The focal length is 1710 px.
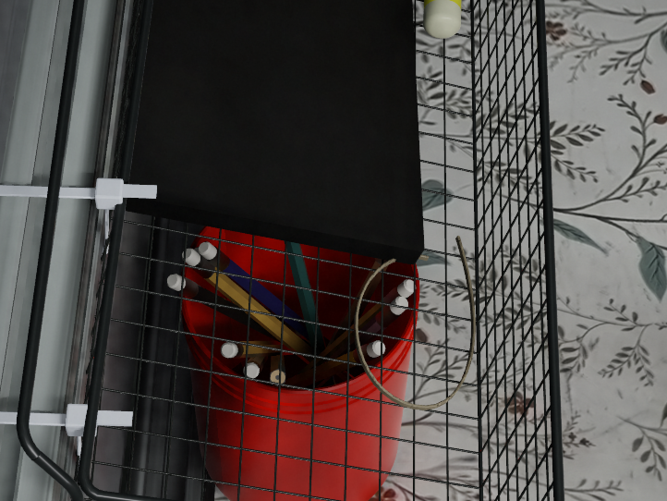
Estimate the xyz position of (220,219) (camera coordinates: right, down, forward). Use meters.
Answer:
(-0.041, -0.011, 0.612)

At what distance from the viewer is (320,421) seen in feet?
2.46

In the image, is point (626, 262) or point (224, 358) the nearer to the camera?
point (224, 358)

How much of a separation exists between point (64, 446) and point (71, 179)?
0.09m

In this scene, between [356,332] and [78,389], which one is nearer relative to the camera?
[78,389]

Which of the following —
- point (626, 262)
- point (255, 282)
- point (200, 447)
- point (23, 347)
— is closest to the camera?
point (23, 347)

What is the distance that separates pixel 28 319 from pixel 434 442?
420 mm

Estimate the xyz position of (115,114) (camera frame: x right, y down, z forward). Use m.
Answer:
(-0.070, -0.044, 0.549)

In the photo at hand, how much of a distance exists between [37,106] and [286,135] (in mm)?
133

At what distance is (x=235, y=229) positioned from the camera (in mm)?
617

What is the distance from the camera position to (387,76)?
662 millimetres

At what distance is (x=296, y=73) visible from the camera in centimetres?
65.0

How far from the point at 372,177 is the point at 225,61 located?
7.1cm

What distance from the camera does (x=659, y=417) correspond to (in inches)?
35.21

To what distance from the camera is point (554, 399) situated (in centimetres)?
53.8

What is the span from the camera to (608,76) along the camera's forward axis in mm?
1008

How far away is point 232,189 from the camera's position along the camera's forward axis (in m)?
0.61
